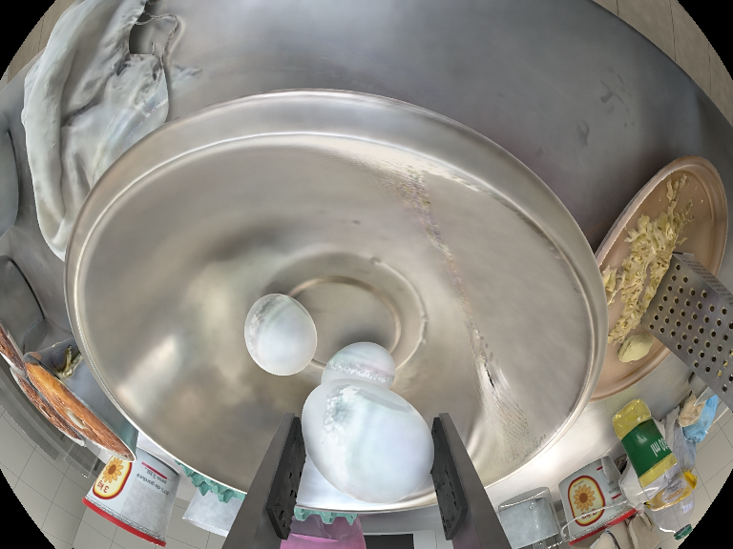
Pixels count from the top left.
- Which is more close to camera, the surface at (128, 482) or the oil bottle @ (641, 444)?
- the oil bottle @ (641, 444)
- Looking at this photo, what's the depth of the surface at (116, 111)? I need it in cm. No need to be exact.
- 11 cm
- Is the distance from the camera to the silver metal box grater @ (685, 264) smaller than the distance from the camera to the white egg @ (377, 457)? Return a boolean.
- false
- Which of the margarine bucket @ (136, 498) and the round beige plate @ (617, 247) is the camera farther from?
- the margarine bucket
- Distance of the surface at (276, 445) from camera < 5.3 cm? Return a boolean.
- false
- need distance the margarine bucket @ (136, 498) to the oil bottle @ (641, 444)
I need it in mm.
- 859 mm
